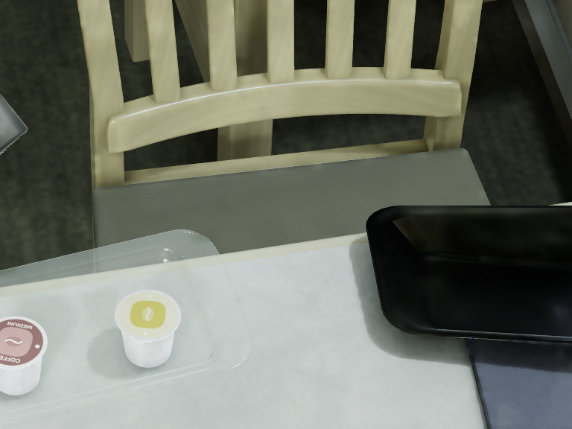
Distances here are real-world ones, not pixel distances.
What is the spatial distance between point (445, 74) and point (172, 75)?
272mm

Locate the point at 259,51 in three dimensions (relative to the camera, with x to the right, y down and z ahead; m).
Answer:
(-0.028, -0.171, 2.398)

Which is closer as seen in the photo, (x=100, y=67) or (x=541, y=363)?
(x=541, y=363)

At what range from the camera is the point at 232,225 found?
7.400ft

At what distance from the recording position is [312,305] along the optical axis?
182.6 centimetres

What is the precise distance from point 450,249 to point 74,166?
1.144 meters

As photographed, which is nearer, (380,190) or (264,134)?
(380,190)

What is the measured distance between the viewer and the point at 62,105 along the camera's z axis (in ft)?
9.801

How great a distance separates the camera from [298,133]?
2972 millimetres

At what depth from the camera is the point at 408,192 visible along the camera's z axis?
2294 mm

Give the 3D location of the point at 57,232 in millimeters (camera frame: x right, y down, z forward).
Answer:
(-285, 22, 2845)

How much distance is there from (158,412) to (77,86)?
1.312 m

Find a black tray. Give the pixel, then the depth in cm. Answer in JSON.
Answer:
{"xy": [453, 262], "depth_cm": 185.1}

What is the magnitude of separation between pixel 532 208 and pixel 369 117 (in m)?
1.174

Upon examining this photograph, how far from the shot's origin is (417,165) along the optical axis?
2.318 m

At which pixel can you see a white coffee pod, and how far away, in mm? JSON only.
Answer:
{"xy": [150, 326], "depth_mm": 1743}

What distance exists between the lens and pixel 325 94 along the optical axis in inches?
88.94

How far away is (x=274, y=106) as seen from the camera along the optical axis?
2258 millimetres

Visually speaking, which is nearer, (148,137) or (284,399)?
(284,399)
